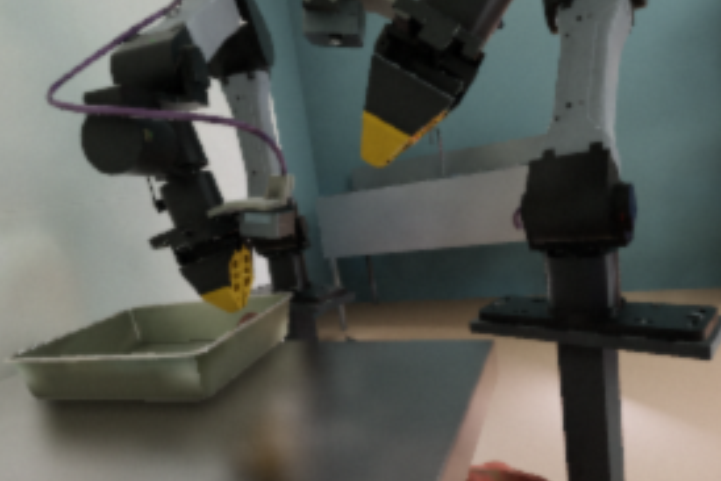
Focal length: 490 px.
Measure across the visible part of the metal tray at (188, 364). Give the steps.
Physical size: about 26.8 cm
Opposite edges: (16, 366), (275, 342)
Apparent size = sqrt((275 - 16)^2 + (366 - 342)^2) = 260 px
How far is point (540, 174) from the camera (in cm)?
44.0
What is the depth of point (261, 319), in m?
0.538
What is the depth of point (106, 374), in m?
0.474
